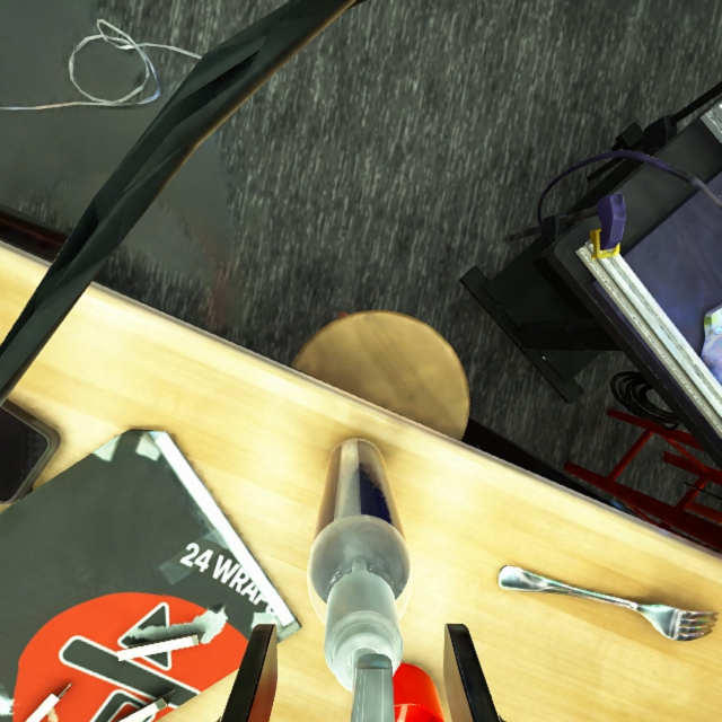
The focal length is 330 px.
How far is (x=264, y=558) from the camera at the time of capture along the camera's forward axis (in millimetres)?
289

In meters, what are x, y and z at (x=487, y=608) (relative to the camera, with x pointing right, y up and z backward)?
(0.112, -0.219, -0.297)

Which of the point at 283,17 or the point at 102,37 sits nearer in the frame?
the point at 283,17

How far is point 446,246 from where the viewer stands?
125.4 centimetres

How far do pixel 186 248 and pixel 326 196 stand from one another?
551 mm

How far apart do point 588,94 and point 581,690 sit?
1.72m

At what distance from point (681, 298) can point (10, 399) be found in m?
0.77

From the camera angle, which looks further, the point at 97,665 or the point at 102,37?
the point at 102,37

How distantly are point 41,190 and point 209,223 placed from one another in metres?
0.62

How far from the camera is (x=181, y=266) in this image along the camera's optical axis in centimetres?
123.8

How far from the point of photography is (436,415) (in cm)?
61.1

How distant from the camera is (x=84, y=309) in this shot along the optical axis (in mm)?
275

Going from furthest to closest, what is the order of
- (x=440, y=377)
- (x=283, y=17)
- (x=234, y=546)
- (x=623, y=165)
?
(x=623, y=165) → (x=440, y=377) → (x=234, y=546) → (x=283, y=17)

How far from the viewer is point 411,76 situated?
1.23 m

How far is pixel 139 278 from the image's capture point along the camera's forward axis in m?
1.24

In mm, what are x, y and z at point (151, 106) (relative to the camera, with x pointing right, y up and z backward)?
(-760, 924, -1217)

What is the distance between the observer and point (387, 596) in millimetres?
123
